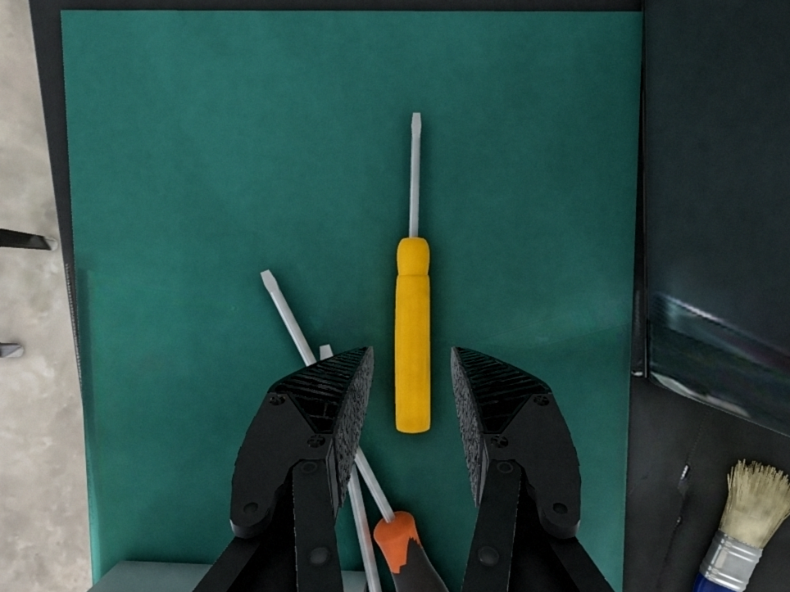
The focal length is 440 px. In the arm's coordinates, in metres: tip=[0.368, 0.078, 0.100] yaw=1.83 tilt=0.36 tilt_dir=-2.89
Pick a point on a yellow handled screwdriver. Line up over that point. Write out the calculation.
Yellow handled screwdriver: at (414, 272)
Going straight down, the gripper lands at: (413, 344)
Offset right in the image ≈ 0.001 m
Offset up in the image ≈ 0.037 m
Image right, in the arm's axes = (cos(yaw), sin(yaw)) = (cos(1.83), sin(1.83)) = (-0.256, 0.967)
Image up, in the arm's axes = (-sin(yaw), cos(yaw)) = (-0.967, -0.256)
Move = offset right · image right + offset up · image up = 0.001 · (-0.256, 0.967) + 0.037 · (-0.967, -0.256) = (-0.036, -0.009) m
Target = tip + move = (0.368, 0.078) + (-0.036, -0.009) = (0.332, 0.069) m
Length of the move = √((-0.036)² + (-0.009)²) = 0.037 m
Already lined up (within 0.02 m)? 0.037 ≥ 0.02, so no
